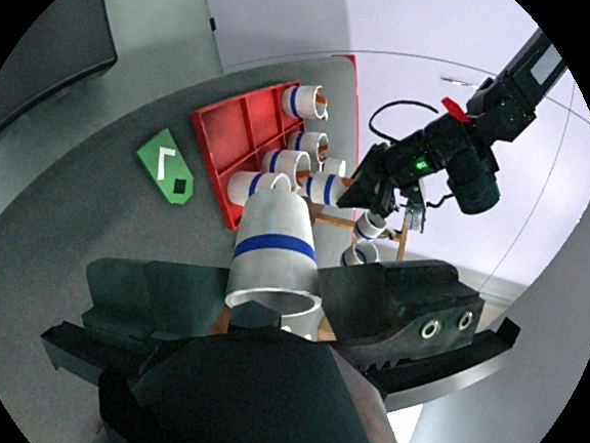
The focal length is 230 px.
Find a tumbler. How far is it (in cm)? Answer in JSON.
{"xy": [270, 224], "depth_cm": 11.9}
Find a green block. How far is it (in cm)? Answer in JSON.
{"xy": [165, 161], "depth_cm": 18.6}
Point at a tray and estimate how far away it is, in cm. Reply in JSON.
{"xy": [236, 129], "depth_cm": 26.0}
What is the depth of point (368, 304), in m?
0.067
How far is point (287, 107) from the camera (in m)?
0.326
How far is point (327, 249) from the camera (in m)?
0.817
